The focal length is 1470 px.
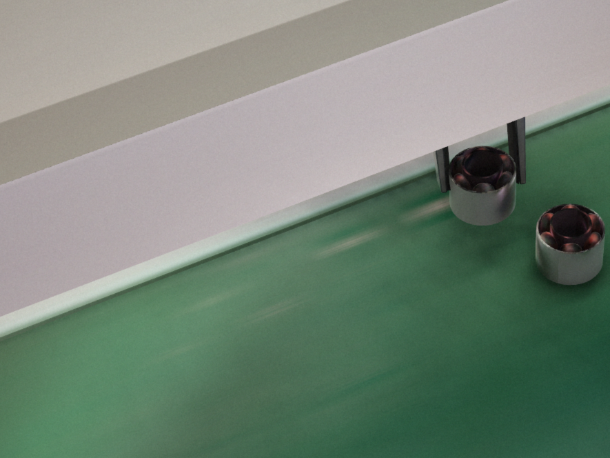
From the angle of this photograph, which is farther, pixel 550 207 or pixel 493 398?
pixel 550 207

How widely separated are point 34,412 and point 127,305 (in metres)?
0.101

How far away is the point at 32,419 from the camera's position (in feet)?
3.109

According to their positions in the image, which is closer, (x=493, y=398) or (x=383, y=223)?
(x=493, y=398)

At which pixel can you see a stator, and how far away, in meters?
[488, 187], 0.969 meters

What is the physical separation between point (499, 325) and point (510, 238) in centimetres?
7.8

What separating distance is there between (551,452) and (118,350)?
11.54 inches

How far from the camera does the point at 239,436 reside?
92.2 centimetres

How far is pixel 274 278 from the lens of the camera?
3.310 ft

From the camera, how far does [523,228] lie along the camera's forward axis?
1.017m

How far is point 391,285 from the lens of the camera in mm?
994

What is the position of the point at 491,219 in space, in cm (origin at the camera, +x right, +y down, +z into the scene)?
(12.6, -0.6, 98.7)

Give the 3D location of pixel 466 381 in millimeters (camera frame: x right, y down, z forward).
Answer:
(103, 97, 934)

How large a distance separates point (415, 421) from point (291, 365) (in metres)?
0.093

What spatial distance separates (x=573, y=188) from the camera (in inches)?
40.86

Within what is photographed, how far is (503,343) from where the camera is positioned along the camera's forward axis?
0.951m

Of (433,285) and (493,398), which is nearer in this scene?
(493,398)

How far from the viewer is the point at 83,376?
0.967 metres
